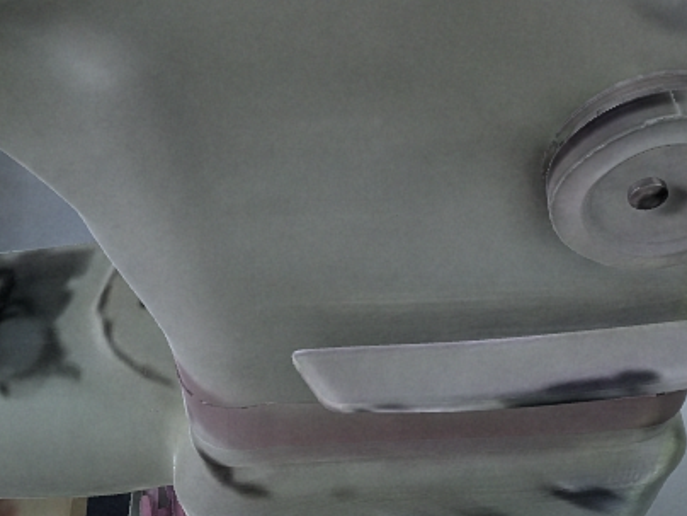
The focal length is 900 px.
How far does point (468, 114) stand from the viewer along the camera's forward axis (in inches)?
6.15

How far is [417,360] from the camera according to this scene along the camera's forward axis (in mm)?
184

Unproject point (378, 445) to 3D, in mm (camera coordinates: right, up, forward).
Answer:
(10, -52, 254)

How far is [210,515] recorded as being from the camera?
274 millimetres

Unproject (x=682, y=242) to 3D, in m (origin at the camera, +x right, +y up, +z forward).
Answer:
(0.066, 0.003, 0.170)

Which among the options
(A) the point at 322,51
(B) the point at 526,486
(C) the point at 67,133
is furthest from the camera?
(B) the point at 526,486

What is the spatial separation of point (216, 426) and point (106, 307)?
71 millimetres

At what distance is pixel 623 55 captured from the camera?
0.476 ft

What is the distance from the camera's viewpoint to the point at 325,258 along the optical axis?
0.620 ft

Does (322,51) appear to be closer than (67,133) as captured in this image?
Yes

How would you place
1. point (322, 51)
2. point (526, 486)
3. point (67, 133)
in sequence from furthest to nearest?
point (526, 486)
point (67, 133)
point (322, 51)

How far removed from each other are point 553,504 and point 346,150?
0.526 ft

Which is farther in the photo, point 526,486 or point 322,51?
point 526,486

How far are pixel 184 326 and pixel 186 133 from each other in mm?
65

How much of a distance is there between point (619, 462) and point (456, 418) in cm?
5.8

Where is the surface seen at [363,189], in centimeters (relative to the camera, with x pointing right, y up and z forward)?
(0.4, 1.3, 17.1)

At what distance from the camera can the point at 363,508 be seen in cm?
27.4

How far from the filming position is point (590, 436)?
25.1 cm

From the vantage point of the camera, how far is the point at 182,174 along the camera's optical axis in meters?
0.171

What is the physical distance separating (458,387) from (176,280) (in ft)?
0.212

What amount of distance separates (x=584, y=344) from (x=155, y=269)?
9.1 cm

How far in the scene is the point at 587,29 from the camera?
0.464 feet
